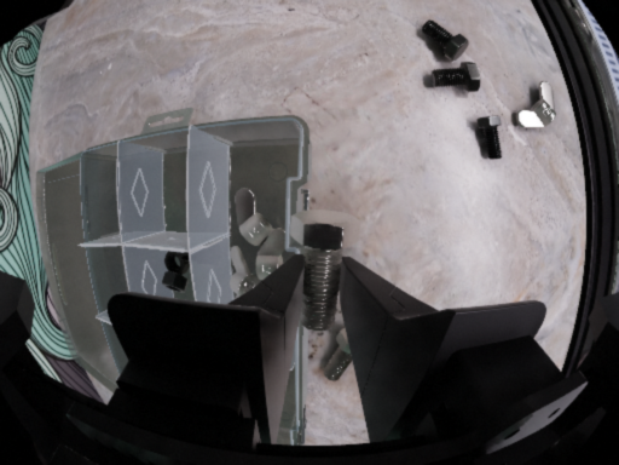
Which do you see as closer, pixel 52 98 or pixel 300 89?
pixel 300 89

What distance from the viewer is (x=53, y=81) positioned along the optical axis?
0.209 metres

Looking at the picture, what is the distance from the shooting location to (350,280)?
0.089 m

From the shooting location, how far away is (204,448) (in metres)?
0.024

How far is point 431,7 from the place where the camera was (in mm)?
144

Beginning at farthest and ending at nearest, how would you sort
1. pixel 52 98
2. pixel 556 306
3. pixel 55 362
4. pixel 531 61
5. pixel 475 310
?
1. pixel 55 362
2. pixel 52 98
3. pixel 556 306
4. pixel 531 61
5. pixel 475 310

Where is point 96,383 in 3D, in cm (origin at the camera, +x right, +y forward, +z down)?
(-36.9, 29.3, 26.1)

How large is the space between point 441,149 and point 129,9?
0.370m

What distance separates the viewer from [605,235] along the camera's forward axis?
0.474ft

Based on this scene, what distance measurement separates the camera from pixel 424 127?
16.6cm

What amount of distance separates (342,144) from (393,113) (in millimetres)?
44

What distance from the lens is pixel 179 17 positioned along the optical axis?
0.569 ft

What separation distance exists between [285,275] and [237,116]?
6.01 inches

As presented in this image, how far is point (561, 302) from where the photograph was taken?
166 millimetres

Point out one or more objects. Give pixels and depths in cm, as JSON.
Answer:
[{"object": "black screw", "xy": [453, 46], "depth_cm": 13.2}, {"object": "silver screw", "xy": [317, 303], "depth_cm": 10.2}, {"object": "silver fastener", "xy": [543, 110], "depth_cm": 13.0}, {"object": "black fastener", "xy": [175, 283], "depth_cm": 19.1}]

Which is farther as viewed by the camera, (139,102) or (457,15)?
(139,102)

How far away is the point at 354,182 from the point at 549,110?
0.174 meters

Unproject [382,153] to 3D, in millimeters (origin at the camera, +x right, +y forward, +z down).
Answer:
(51, 174, -56)
